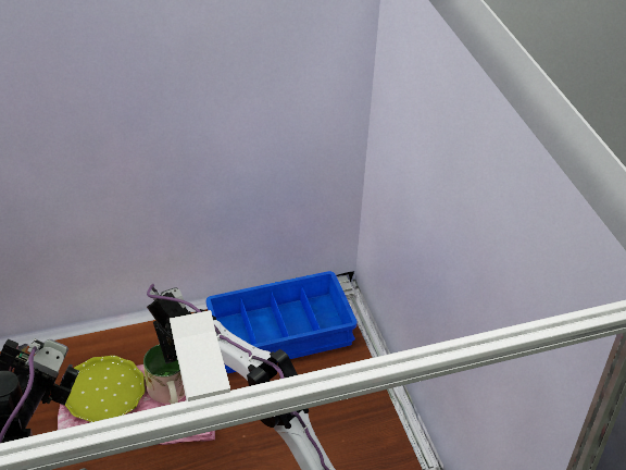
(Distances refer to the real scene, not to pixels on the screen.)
Point (x=279, y=115) and point (x=141, y=145) are 0.33 metres apart.
When point (x=299, y=190) and point (x=137, y=67) are compared by distance to the camera, the closer is point (x=137, y=67).
The distance from the camera to point (x=141, y=145) is 2.10 metres.
The estimated depth of point (x=621, y=318) from the camera is 1.17 metres.
Point (x=279, y=115) appears at a camera distance of 2.16 metres.
Point (x=545, y=42) lies at a distance from point (x=137, y=67) of about 0.98 metres.
The photo places point (x=596, y=124) at a depth of 2.48 metres.
